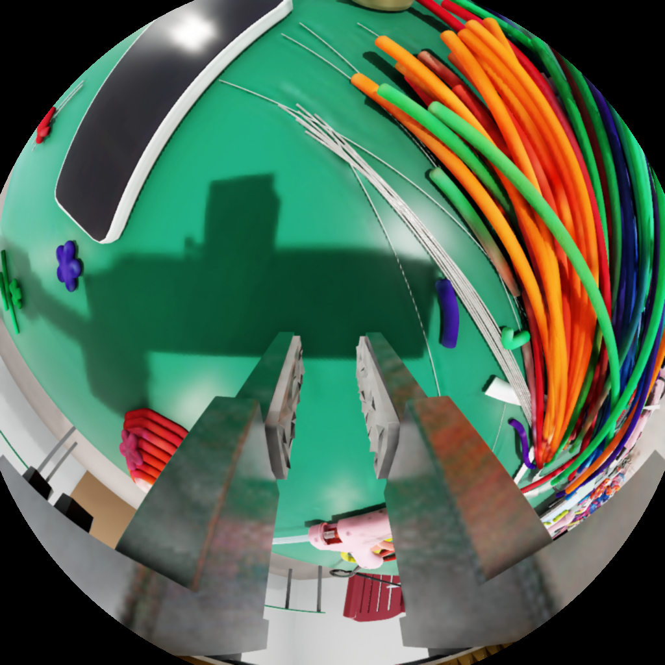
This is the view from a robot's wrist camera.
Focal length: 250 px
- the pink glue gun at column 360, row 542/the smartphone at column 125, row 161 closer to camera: the smartphone
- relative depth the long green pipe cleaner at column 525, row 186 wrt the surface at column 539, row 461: -0.087m
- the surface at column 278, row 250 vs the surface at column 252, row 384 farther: the surface at column 278, row 250
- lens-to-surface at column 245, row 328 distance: 0.107m
